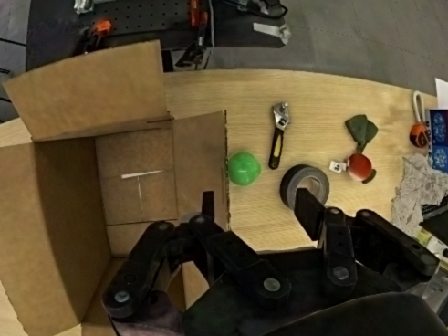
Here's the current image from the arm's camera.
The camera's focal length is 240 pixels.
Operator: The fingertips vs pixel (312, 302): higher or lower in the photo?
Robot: Higher
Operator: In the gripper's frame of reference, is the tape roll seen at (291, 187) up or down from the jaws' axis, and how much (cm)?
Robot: Down: 13.5 centimetres
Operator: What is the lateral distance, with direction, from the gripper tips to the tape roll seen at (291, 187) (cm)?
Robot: Right: 17.1 centimetres
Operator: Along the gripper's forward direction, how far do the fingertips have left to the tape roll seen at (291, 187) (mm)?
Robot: 355 millimetres
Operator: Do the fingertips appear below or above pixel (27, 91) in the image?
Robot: Below
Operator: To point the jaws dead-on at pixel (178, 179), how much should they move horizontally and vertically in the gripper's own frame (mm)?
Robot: Left: 69 millimetres and down: 28 millimetres
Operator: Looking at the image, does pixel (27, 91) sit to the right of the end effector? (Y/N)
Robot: N
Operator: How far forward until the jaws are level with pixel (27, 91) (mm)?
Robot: 81 millimetres
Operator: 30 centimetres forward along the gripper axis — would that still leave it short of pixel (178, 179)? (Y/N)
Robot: N
